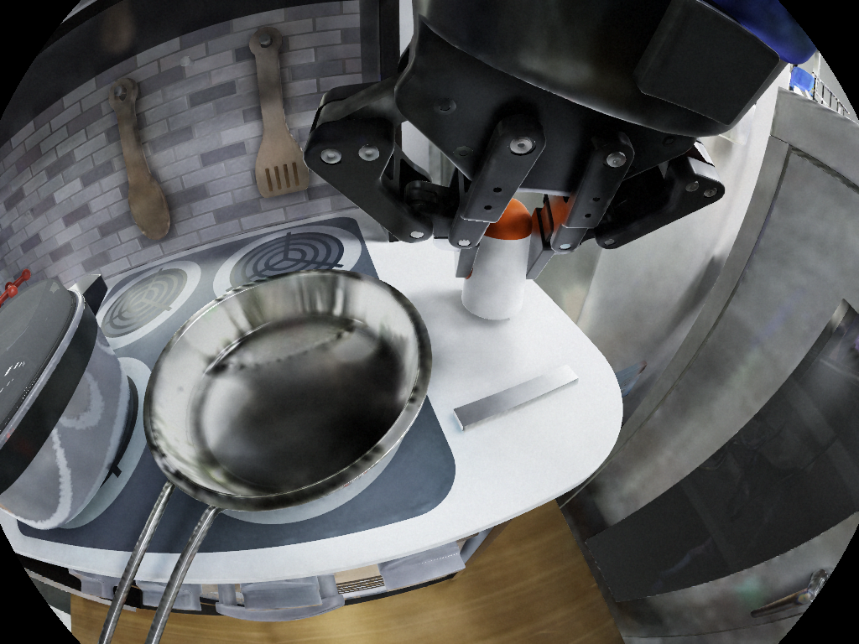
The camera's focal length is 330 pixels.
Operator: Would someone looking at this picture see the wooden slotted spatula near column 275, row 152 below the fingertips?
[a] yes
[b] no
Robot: b
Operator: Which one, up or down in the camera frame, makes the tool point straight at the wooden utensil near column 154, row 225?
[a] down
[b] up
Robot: b
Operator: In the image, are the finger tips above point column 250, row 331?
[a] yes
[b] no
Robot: a
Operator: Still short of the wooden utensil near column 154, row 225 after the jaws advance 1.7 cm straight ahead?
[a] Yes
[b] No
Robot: a
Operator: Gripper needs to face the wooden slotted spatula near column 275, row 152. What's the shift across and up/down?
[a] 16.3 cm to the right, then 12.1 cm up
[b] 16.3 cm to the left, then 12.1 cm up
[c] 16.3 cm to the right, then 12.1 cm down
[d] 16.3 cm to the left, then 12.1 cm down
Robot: b
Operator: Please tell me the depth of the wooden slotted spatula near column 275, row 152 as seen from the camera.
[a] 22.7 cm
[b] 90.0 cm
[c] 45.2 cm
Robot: a
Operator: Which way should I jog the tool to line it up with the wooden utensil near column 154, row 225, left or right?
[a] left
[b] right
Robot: a
